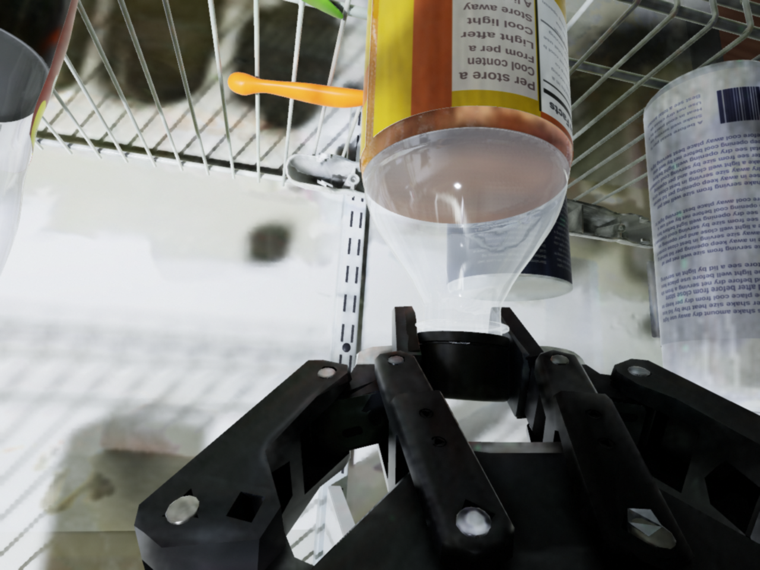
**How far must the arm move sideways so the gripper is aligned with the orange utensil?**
Left: 5.2 centimetres

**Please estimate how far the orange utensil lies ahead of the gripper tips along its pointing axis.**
19.0 centimetres

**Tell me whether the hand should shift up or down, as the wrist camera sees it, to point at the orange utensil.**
Up

